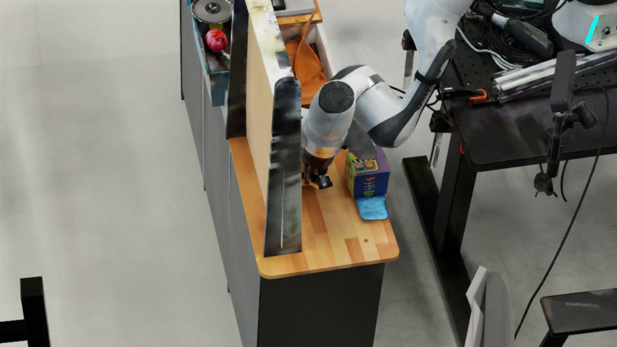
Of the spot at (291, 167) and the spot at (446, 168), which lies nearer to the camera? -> The spot at (291, 167), I think.
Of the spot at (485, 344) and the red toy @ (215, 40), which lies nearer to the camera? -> The spot at (485, 344), I think.
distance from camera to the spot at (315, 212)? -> Around 3.25 meters.
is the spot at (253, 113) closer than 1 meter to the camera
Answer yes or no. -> no
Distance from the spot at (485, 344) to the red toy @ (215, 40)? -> The distance is about 1.06 meters.
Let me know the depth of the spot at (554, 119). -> About 3.17 meters.
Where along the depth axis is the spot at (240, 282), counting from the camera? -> 3.55 meters from the camera.
